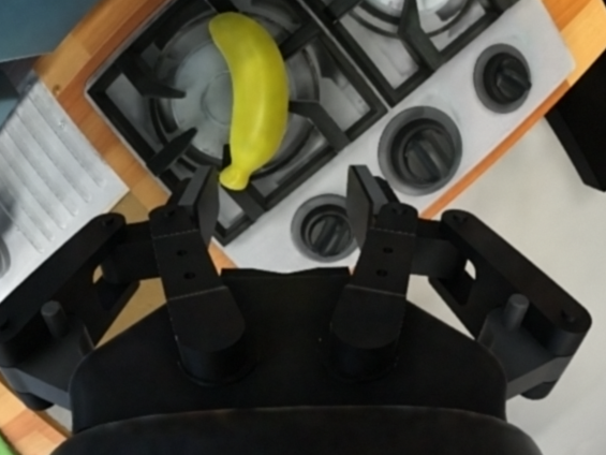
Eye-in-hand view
From the lens, the stove knob at x=327, y=225 is about 0.239 meters away.
Straight-line distance, the stove knob at x=327, y=225 to the yellow banana at x=261, y=91: 0.099 meters.
In this image, the depth of the yellow banana at x=261, y=91 is roughly 0.171 meters.
Relative to the camera, point x=315, y=317 sits at a depth of 0.077 meters.
Point x=19, y=219 lies at roughly 0.258 meters from the camera.
Of point x=113, y=342 and point x=146, y=182, the camera is closer to point x=113, y=342.
In this photo, of point x=284, y=184 and point x=379, y=278, the more distant one is point x=284, y=184.
